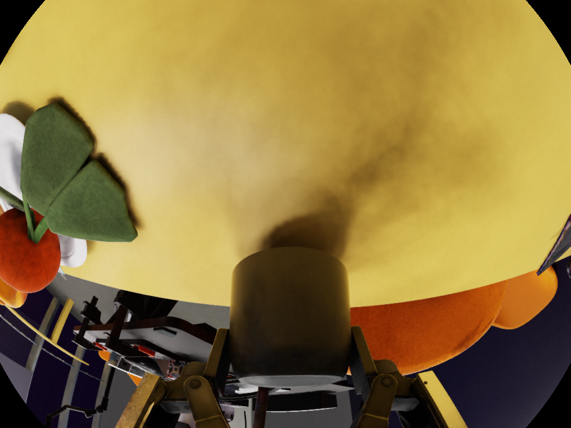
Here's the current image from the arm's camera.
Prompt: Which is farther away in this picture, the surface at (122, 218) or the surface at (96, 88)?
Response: the surface at (122, 218)

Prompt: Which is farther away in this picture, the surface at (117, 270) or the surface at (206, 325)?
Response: the surface at (206, 325)

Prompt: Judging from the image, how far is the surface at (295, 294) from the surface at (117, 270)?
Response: 7.5in

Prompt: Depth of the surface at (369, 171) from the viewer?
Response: 4.7in

